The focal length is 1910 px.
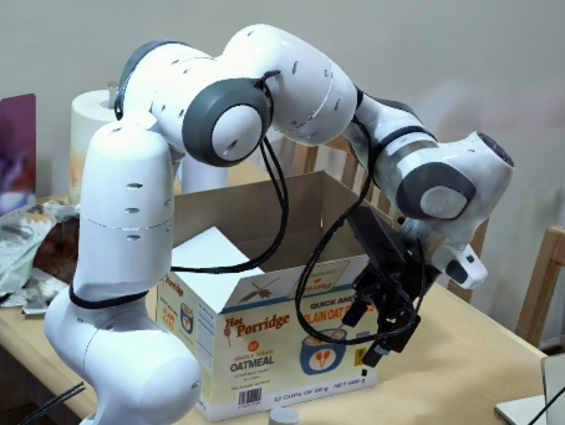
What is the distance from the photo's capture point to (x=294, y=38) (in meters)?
2.28

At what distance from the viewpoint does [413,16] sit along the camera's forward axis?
3.90m

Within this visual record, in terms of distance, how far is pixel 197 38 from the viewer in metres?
3.60

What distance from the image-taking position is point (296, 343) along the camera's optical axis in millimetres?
2883

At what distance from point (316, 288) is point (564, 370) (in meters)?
0.39

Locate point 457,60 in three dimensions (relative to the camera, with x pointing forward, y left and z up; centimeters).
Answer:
(402.3, -36.6, 31.8)

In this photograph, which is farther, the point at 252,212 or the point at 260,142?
the point at 252,212

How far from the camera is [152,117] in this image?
2206mm

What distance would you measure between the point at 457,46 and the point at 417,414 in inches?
49.78

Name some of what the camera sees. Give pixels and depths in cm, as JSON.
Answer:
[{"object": "purple strip", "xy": [21, 110], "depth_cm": 326.5}]

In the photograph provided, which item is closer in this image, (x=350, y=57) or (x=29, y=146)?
(x=29, y=146)

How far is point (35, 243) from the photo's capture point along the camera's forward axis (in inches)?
123.38

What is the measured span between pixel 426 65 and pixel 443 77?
0.06 m

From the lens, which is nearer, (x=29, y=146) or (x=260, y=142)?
(x=260, y=142)

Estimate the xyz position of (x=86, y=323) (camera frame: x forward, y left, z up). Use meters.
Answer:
(2.302, 0.237, -0.134)

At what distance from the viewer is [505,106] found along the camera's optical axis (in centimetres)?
416.4

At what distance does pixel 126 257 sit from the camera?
221.8cm

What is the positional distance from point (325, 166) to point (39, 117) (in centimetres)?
70.5
